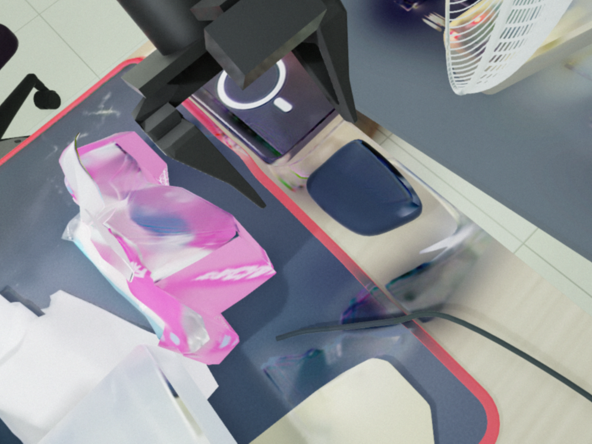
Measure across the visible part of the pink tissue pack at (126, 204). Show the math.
Actual span ~ 13.5 cm
Edges: (70, 143), (223, 311)
Span in pixels = sqrt((223 - 70)**2 + (311 - 143)**2) = 227 px
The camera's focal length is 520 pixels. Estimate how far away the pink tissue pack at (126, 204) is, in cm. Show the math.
Distance from the camera = focal length * actual span / span in pixels = 520 * 13.5 / 227 = 30.9 cm
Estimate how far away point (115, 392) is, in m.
0.284
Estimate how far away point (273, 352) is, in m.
0.325
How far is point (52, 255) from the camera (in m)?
0.384
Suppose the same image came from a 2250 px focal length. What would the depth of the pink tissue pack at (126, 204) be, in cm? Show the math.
Distance from the camera = focal length * actual span / span in pixels = 2250 * 13.5 / 227 = 133.8 cm
